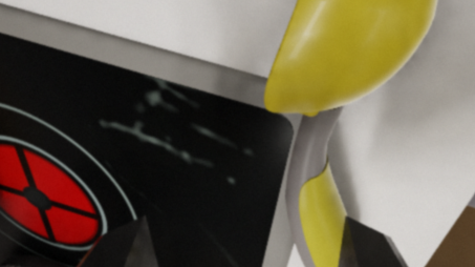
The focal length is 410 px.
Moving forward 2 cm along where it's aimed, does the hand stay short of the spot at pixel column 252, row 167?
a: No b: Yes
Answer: b
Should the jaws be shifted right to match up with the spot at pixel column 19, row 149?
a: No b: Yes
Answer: a
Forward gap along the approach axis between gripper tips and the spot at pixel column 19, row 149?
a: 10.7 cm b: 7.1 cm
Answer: b
